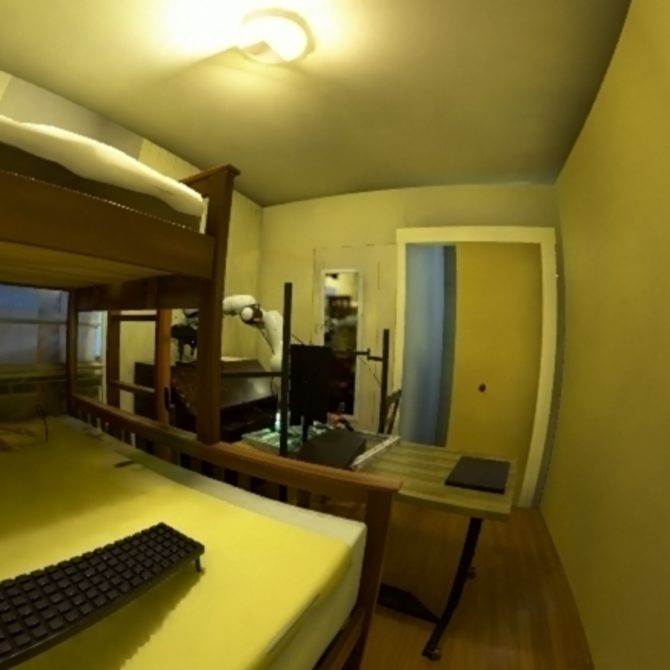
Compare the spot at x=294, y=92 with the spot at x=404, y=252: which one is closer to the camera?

The spot at x=294, y=92 is closer.

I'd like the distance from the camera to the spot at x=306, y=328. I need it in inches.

That's 117.6 inches.

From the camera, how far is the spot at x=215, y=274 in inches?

37.2 inches from the camera.

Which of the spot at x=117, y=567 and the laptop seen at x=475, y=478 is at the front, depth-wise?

Looks like the spot at x=117, y=567.

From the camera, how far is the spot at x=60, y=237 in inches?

19.9 inches from the camera.

